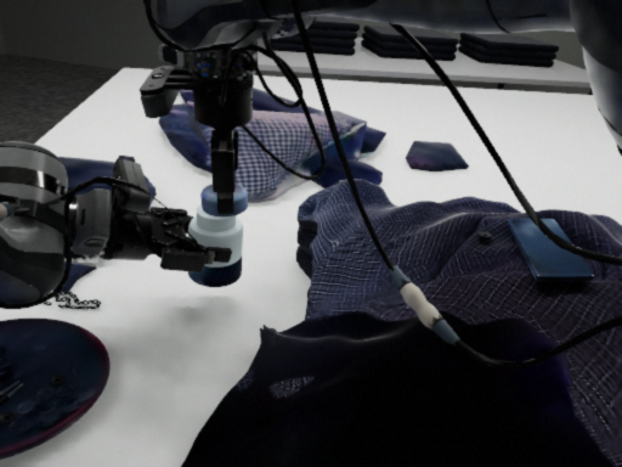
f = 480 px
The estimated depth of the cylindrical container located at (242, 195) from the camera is 66.9 cm.
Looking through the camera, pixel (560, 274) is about 55.2 cm away.
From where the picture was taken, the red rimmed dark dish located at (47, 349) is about 67.4 cm away.
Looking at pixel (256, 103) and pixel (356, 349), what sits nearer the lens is pixel (356, 349).
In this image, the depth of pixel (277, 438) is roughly 47.7 cm.
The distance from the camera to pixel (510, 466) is 44.1 cm.
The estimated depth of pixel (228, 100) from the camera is 57.7 cm.
